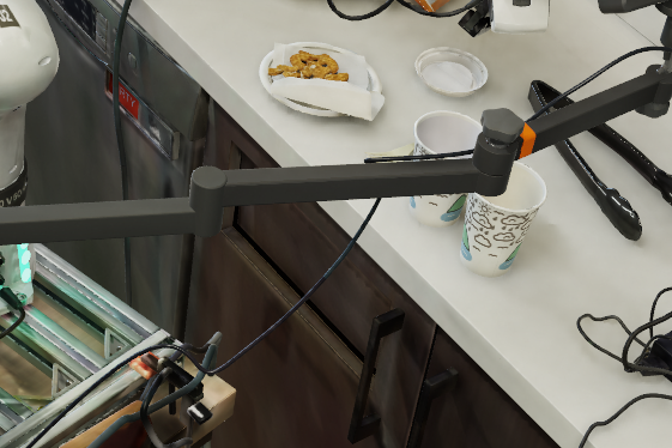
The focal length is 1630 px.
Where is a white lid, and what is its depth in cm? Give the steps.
Position in the image: (464, 66)
Opposite edges: (416, 71), (487, 71)
Span in pixels = 487 - 416 = 71 px
Actual span ≈ 9.3 cm
Depth = focal length * actual span / span in pixels = 1630 * 9.3 / 71 = 213.5 cm
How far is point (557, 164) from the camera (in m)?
2.025
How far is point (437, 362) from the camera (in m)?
1.887
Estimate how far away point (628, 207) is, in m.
1.931
